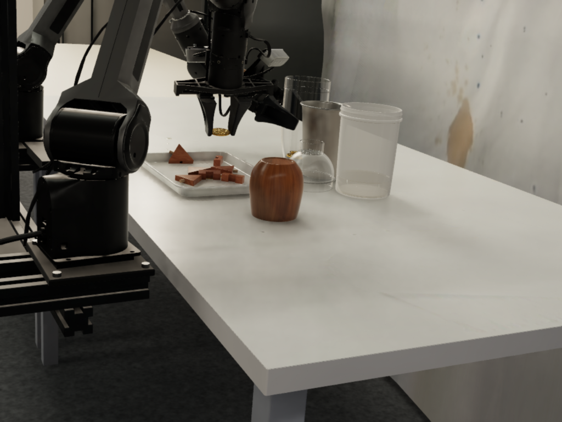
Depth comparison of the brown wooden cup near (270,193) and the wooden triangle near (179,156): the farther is the wooden triangle.
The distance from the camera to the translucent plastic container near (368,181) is 1.21 m.
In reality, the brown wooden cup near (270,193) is 0.08 m wide.
